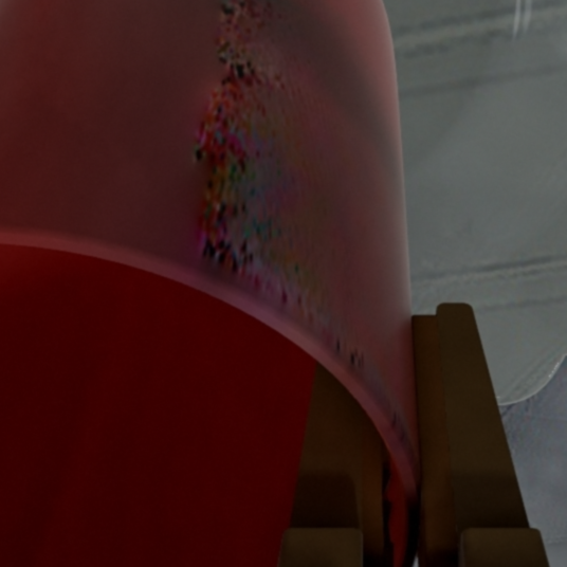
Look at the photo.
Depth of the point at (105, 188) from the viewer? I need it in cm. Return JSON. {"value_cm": 8.9}
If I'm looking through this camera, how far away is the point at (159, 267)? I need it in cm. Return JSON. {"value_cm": 8.5}
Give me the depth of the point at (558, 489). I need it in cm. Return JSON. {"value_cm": 30.8}
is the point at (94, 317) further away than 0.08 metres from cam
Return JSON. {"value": true}
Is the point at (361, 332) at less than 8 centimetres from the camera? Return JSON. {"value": false}
